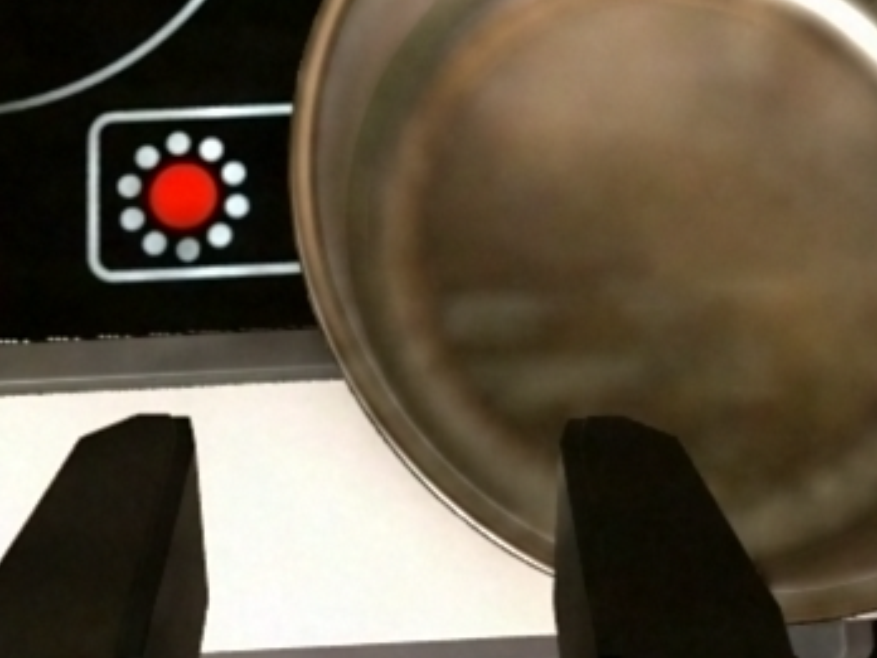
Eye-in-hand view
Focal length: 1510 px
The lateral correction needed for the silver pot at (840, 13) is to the right.
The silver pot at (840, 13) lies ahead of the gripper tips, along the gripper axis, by 115 mm.
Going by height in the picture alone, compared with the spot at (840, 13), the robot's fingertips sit lower.
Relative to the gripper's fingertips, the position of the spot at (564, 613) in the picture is lower.
